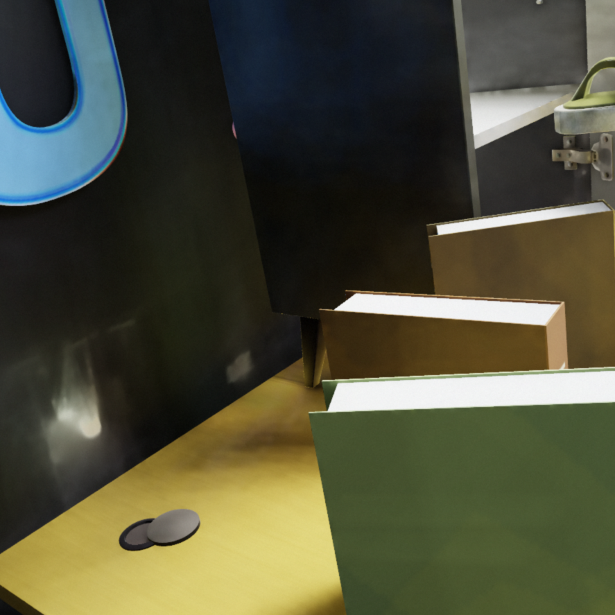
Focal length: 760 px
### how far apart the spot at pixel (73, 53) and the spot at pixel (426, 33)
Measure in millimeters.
411

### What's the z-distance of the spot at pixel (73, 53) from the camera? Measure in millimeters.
874

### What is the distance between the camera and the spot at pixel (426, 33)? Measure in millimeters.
721

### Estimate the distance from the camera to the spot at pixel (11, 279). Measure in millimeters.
845

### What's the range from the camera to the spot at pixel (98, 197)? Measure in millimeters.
939

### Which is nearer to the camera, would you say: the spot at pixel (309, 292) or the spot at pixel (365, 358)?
spot at pixel (365, 358)

